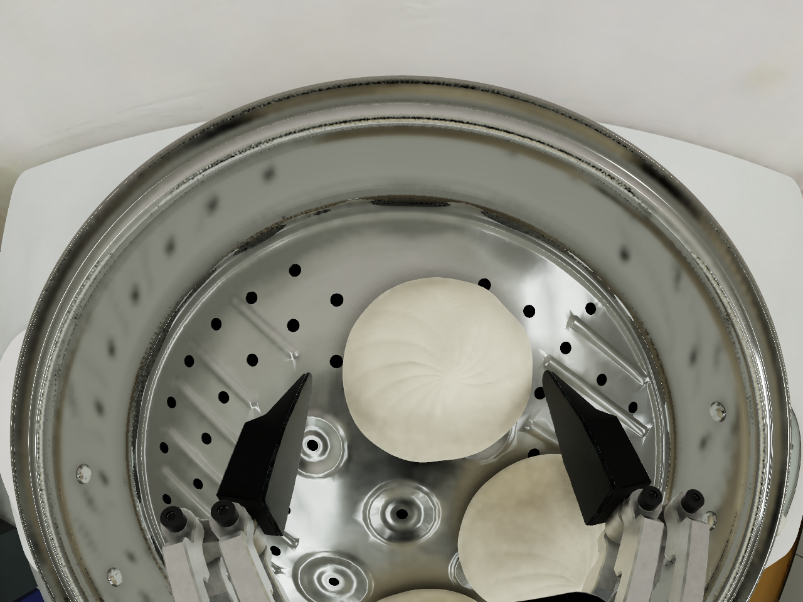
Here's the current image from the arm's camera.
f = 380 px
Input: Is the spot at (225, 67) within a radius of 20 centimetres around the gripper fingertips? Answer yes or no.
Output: No.
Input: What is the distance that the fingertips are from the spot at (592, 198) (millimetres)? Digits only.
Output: 87
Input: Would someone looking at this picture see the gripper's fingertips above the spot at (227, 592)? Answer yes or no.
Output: Yes.
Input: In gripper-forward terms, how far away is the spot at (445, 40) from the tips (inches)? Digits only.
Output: 9.0
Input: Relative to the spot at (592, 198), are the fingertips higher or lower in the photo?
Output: Lower.
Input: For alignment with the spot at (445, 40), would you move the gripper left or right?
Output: right
